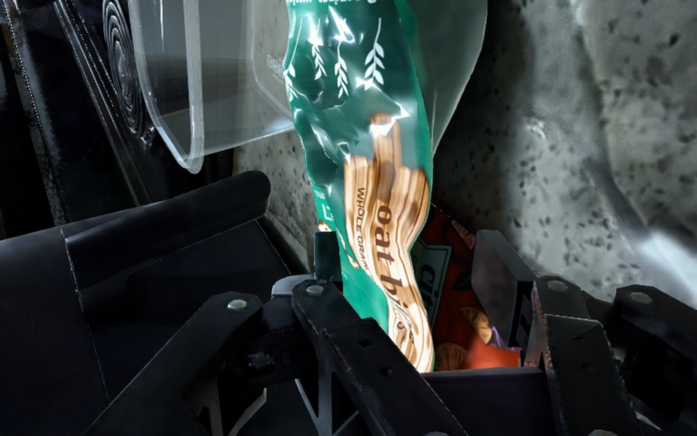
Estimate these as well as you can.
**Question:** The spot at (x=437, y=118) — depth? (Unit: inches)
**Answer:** 7.1

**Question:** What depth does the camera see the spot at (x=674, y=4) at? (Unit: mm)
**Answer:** 137

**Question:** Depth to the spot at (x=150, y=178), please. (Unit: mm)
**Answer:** 576

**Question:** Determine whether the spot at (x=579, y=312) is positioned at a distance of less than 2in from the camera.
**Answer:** no

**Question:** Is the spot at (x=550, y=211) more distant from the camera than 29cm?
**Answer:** no

